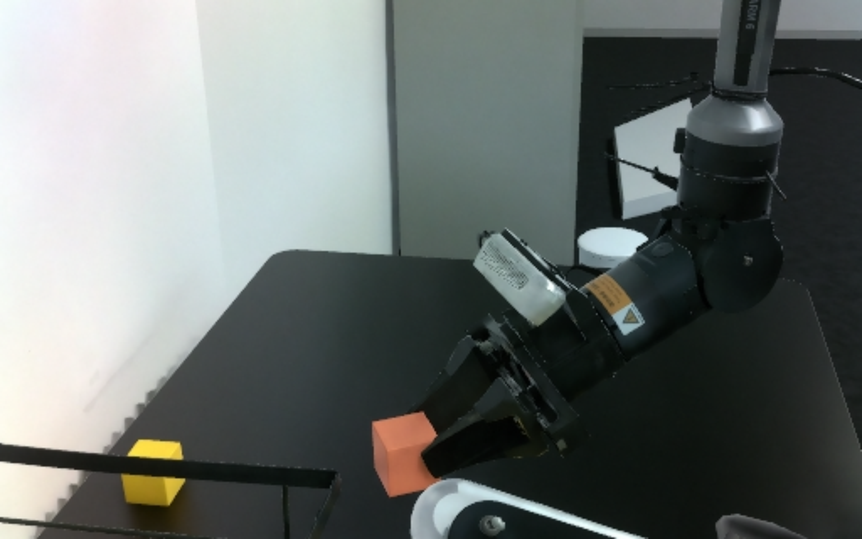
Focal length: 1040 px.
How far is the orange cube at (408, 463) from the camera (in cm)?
65.7
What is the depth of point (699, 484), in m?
0.79
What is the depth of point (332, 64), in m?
1.98
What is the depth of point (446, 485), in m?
0.30
